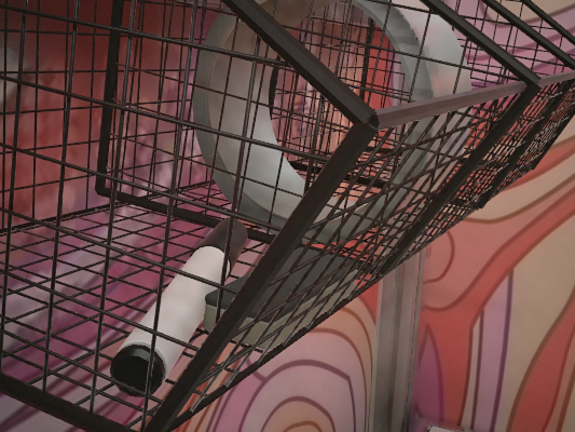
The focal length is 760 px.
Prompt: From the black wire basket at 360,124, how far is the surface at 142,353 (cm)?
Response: The black wire basket at 360,124 and the surface at 142,353 are 7.1 cm apart.

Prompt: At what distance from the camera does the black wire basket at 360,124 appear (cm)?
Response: The camera is separated from the black wire basket at 360,124 by 10.9 cm.

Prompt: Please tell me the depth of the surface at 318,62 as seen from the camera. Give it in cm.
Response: From the lens, the surface at 318,62 is about 11.3 cm away.

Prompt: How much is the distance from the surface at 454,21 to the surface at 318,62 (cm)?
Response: Taking depth into account, the surface at 454,21 and the surface at 318,62 are 11.4 cm apart.

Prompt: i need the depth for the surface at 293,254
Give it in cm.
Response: Looking through the camera, the surface at 293,254 is about 22.5 cm away.

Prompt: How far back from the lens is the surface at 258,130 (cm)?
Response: Looking through the camera, the surface at 258,130 is about 30.1 cm away.

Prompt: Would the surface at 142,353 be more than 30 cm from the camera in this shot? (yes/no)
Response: No

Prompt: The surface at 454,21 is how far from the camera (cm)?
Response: The depth of the surface at 454,21 is 21.3 cm.

